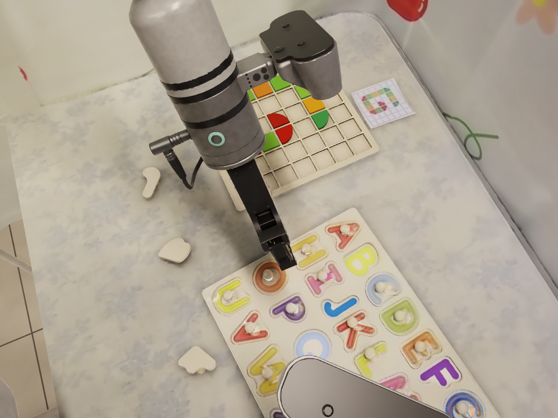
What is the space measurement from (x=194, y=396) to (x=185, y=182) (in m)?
0.279

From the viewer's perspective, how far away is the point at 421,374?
0.546m

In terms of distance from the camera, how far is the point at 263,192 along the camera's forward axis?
0.410 m

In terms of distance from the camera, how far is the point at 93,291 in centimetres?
60.1

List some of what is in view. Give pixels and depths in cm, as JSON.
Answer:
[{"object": "alphabet peg puzzle board", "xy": [320, 344], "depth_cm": 56.3}, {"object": "beige wooden grid board", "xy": [306, 147], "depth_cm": 67.1}]

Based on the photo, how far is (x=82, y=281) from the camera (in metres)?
0.606

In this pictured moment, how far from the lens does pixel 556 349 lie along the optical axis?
55.6 centimetres

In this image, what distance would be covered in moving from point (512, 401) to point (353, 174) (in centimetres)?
33.5

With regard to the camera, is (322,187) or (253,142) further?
(322,187)

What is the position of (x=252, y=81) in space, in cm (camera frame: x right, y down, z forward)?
(-2.0, -9.7, 35.6)

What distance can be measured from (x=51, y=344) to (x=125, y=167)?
25.0cm

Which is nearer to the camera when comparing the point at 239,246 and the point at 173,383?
the point at 173,383

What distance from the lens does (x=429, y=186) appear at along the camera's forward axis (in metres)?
0.647

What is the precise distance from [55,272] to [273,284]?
28.2 centimetres

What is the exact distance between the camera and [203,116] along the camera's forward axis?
34.8 centimetres

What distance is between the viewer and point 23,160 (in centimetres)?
68.2

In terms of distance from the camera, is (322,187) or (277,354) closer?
(277,354)

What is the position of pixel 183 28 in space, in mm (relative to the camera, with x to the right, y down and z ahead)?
(-62, -118, 306)
